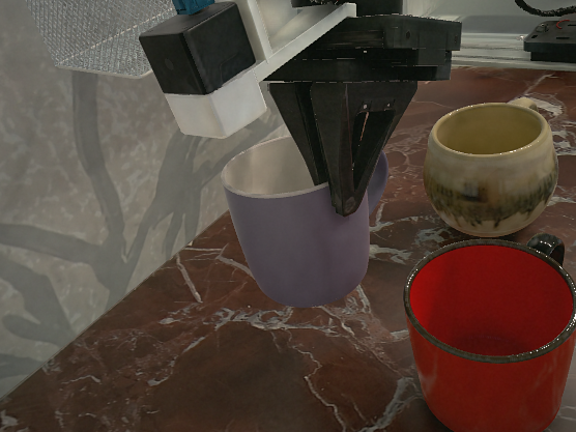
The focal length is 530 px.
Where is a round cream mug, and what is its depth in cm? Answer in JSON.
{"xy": [499, 184], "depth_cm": 38.6}
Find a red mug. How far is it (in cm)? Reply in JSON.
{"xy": [502, 315], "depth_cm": 34.4}
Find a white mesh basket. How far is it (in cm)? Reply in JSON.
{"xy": [60, 65], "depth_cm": 43.5}
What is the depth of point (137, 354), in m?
0.43
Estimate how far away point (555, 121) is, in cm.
55.6
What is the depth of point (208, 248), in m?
0.53
